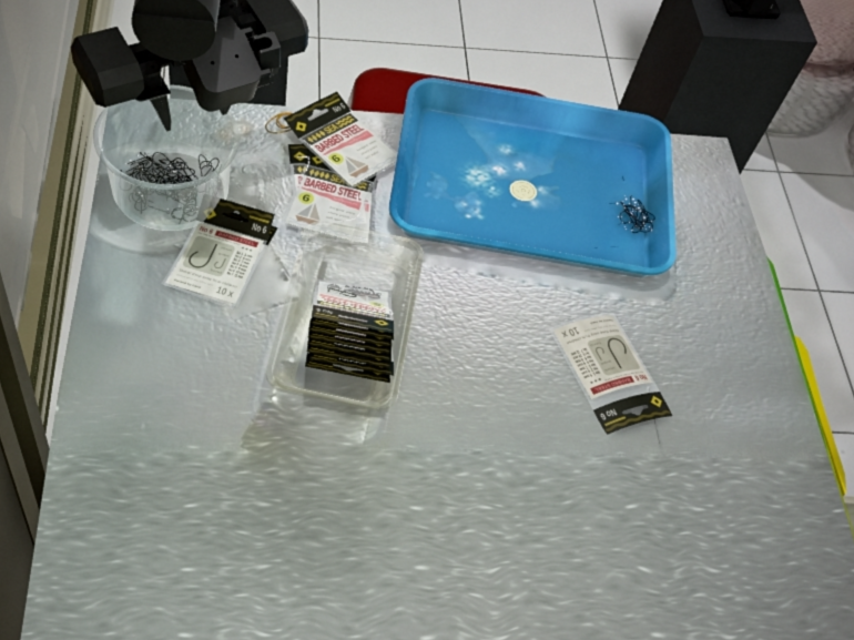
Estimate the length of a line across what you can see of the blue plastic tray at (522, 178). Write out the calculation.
Actual span: about 27.6 cm
Edge pixels: (397, 153), (674, 201)
Span in the image = sqrt((674 - 397)^2 + (201 - 153)^2) = 281 px
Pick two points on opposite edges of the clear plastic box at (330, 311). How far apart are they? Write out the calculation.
Actual span: about 11.2 cm
Edge pixels: (284, 302), (410, 328)
Span in the image = sqrt((410 - 284)^2 + (328 - 302)^2) = 129 px
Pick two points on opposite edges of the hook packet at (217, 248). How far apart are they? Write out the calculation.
Actual span: about 7.0 cm
Edge pixels: (188, 235), (255, 266)
Span in the image = sqrt((255 - 188)^2 + (266 - 235)^2) = 74 px
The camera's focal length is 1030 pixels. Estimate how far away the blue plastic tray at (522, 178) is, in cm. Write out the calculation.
Distance = focal length * actual span / span in the image = 1030 * 27.6 / 281 = 101.2 cm
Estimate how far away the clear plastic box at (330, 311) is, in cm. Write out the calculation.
Distance = focal length * actual span / span in the image = 1030 * 11.2 / 129 = 89.4 cm
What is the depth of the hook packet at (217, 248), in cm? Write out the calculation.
Distance = focal length * actual span / span in the image = 1030 * 7.0 / 74 = 97.4 cm
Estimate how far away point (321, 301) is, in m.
0.89
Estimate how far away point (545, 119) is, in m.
1.08
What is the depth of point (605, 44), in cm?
235.0
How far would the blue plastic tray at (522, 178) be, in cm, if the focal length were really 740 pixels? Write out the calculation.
Distance = focal length * actual span / span in the image = 740 * 27.6 / 281 = 72.7 cm
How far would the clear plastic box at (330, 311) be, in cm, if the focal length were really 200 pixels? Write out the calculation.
Distance = focal length * actual span / span in the image = 200 * 11.2 / 129 = 17.4 cm
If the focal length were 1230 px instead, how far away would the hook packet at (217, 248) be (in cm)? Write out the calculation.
Distance = focal length * actual span / span in the image = 1230 * 7.0 / 74 = 116.4 cm
